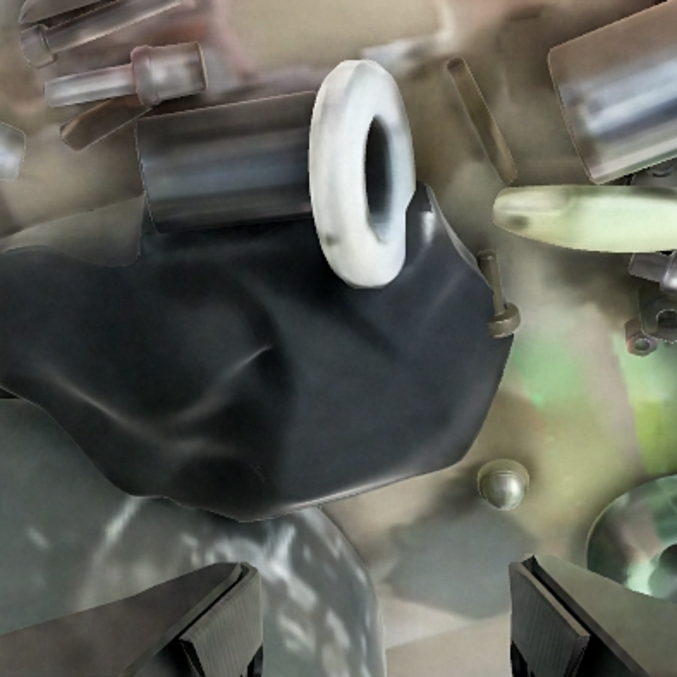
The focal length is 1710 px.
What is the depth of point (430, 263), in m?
0.32
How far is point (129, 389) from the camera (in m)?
0.31
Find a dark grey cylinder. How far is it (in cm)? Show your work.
Pixel: (260, 176)
Opposite edges: (225, 105), (238, 224)
Apparent size = sqrt((238 - 225)^2 + (224 - 105)^2) = 120 px
Physical size ≈ 2.1 cm
Distance from the camera = focal length * physical size / apparent size = 1710 * 2.1 / 120 = 29.9 cm
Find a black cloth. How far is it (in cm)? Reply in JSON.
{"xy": [165, 401], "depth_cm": 30.7}
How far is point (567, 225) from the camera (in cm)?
32.0
